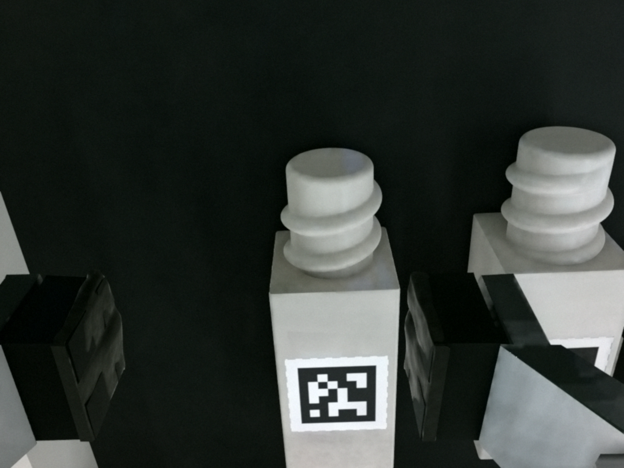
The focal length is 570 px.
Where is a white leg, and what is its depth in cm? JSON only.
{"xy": [319, 272], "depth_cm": 13.4}
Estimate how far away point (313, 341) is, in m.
0.137
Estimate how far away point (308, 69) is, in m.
0.135
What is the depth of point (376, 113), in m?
0.141
